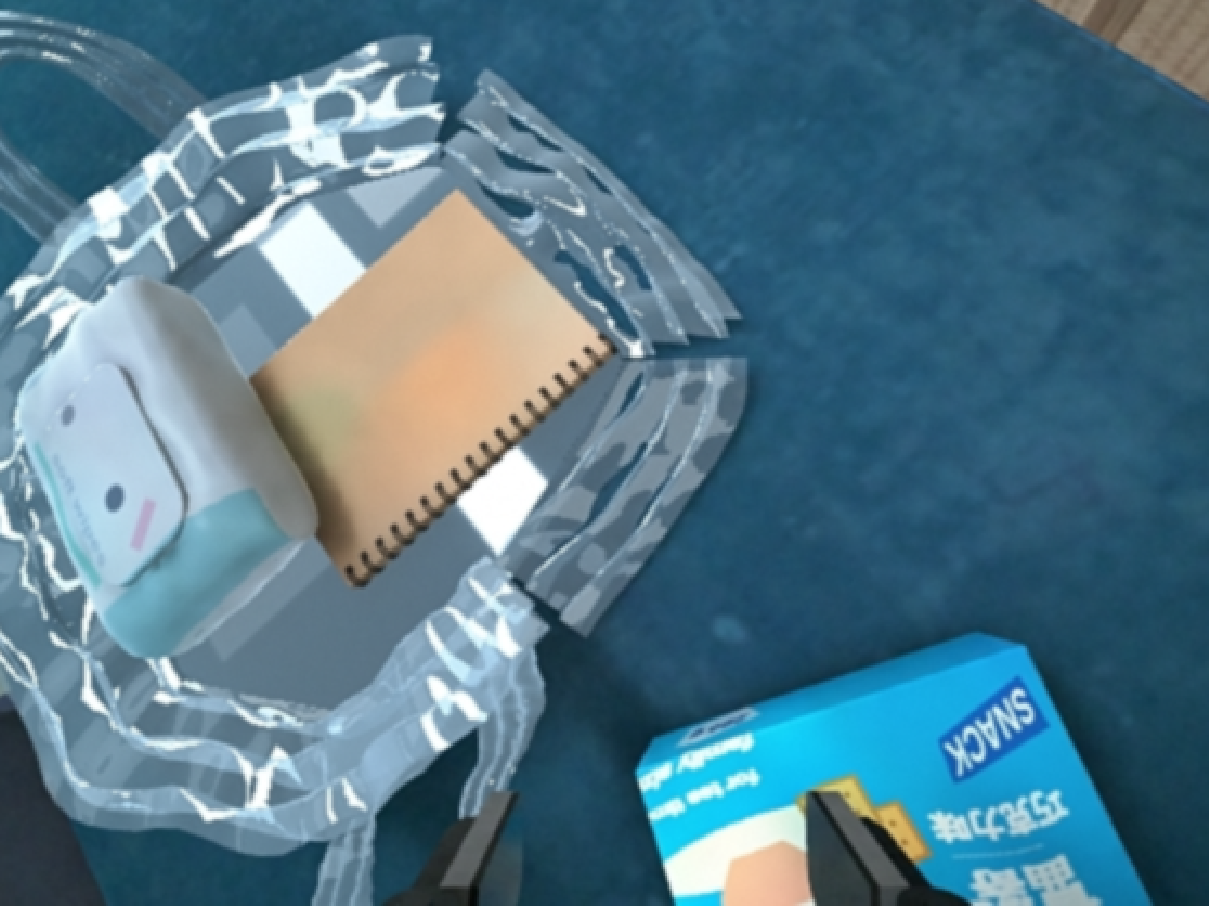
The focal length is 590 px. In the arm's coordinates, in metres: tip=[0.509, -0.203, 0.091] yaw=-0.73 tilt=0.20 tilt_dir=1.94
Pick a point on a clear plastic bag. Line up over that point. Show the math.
Clear plastic bag: at (256, 714)
Going straight down, the gripper lands at: (707, 694)
Gap right in the image: about -0.234 m
Gap up in the image: about -0.015 m
Image right, in the arm's axes = (cos(yaw), sin(yaw)) = (cos(-0.73), sin(-0.73)) = (0.745, -0.667)
Image up, in the arm's axes = (-sin(yaw), cos(yaw)) = (0.667, 0.745)
Move = gap right * image right + gap up * image up = -0.234 * (0.745, -0.667) + (-0.015) * (0.667, 0.745) = (-0.184, 0.145) m
Goal = tip + move = (0.509, -0.203) + (-0.184, 0.145) = (0.325, -0.058) m
Length of the move = sqrt((-0.184)^2 + 0.145^2) = 0.234 m
Already lined up (within 0.02 m)? 0.234 >= 0.02, so no
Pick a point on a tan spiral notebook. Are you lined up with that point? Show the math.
Tan spiral notebook: at (397, 454)
Going straight down, the gripper lands at: (707, 694)
Gap right in the image: about -0.167 m
Gap up in the image: about 0.120 m
Image right, in the arm's axes = (cos(yaw), sin(yaw)) = (cos(-0.73), sin(-0.73)) = (0.745, -0.667)
Image up, in the arm's axes = (-sin(yaw), cos(yaw)) = (0.667, 0.745)
Move = gap right * image right + gap up * image up = -0.167 * (0.745, -0.667) + 0.120 * (0.667, 0.745) = (-0.044, 0.201) m
Goal = tip + move = (0.509, -0.203) + (-0.044, 0.201) = (0.465, -0.002) m
Length of the move = sqrt((-0.044)^2 + 0.201^2) = 0.206 m
Lined up (within 0.02 m)? 0.206 >= 0.02, so no
